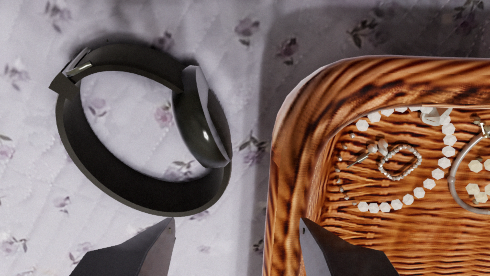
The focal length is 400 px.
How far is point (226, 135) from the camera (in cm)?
16.7
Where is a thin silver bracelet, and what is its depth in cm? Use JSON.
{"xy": [473, 142], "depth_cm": 18.4}
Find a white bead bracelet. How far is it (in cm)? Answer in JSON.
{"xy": [442, 118], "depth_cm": 17.5}
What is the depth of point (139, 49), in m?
0.158
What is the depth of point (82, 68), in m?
0.140
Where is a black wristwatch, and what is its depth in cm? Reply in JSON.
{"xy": [206, 123], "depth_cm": 14.8}
